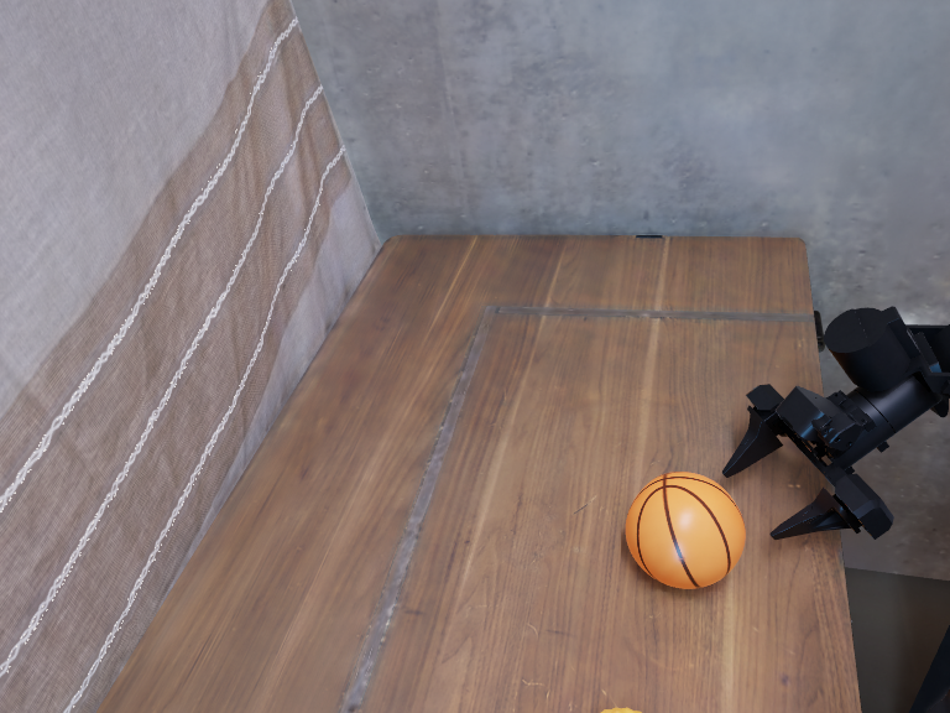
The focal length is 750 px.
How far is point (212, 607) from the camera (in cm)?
86.5
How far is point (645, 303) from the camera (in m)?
1.172
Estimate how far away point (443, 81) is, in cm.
123.9
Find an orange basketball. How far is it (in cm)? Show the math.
Position in the image: (673, 527)
Endpoints: (643, 488), (728, 574)
Span in pixels = sqrt((728 - 643)**2 + (574 - 488)**2) = 121 px
True span ~ 11.4 cm
Distance = focal length * true span / span in pixels = 750 * 11.4 / 121 = 70.7 cm
